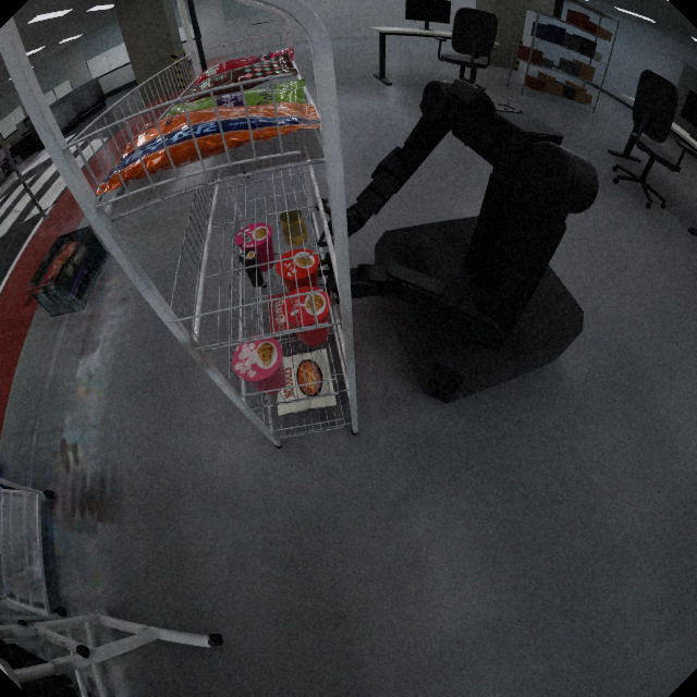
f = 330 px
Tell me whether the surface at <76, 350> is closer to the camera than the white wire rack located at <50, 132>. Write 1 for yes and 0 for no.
0

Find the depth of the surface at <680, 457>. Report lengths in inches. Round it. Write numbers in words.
thirty-three inches

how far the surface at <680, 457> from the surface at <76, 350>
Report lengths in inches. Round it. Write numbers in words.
one hundred twelve inches

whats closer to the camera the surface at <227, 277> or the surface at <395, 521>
the surface at <395, 521>

